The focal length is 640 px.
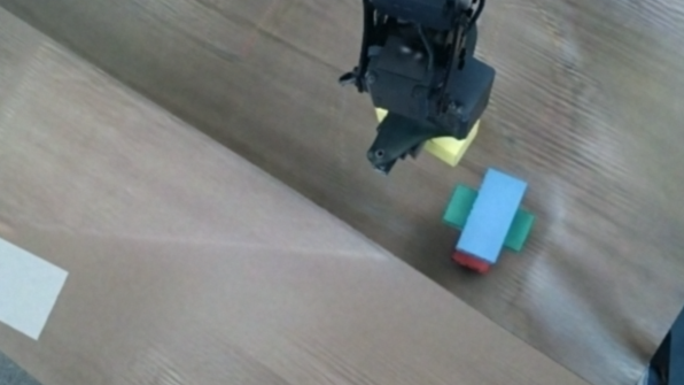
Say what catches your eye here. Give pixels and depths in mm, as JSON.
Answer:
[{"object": "blue cuboid", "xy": [490, 200], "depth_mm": 444}]

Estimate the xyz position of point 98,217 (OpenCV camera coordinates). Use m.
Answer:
(-0.168, 0.017, 0.443)

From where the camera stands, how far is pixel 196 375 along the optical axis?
418 mm

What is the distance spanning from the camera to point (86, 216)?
0.445 metres

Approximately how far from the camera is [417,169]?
542 mm

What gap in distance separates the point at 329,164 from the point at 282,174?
0.138 ft

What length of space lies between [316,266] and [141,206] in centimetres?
12.8

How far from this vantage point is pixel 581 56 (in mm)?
533

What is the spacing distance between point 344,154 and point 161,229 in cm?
18.1

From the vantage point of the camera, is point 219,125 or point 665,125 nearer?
point 665,125

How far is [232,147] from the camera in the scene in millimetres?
571

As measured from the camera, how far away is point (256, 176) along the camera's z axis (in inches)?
16.91

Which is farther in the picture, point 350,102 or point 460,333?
point 350,102

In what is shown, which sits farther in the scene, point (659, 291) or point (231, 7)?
point (231, 7)

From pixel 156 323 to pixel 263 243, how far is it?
3.51 inches

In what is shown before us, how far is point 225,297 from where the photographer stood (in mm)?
422

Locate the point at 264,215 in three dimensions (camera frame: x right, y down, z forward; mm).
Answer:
(-51, 15, 425)

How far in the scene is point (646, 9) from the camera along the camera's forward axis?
530 mm
